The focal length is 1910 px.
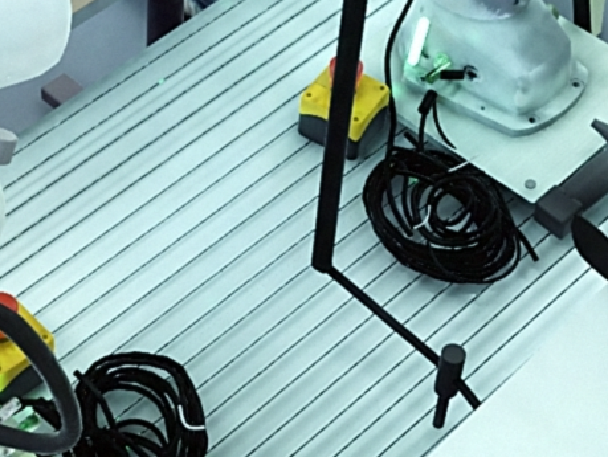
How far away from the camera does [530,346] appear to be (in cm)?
198.5

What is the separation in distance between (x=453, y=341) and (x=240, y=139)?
0.35 meters

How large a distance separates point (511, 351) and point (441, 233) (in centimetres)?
14.8

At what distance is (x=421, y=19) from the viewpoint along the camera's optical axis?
211.3 centimetres

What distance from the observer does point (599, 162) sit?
2.08 meters

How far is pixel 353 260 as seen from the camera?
2038 millimetres

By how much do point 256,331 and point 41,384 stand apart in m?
0.23

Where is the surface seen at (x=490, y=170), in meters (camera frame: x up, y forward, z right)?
(0.064, 2.089, 0.204)

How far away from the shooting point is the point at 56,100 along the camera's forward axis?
10.235ft

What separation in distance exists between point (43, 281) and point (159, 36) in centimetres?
86.3

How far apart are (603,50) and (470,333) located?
1.391ft

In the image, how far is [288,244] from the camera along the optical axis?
2045 millimetres

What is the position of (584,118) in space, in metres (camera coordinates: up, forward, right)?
(0.123, 2.142, 0.315)

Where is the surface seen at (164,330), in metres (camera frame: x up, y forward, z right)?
(-0.104, 1.963, -0.143)

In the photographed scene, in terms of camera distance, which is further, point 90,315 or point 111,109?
point 111,109

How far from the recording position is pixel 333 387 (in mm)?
1935

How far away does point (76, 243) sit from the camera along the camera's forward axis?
2.02 meters

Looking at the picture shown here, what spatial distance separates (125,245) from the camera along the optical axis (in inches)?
79.81

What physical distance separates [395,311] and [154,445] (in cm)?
30.4
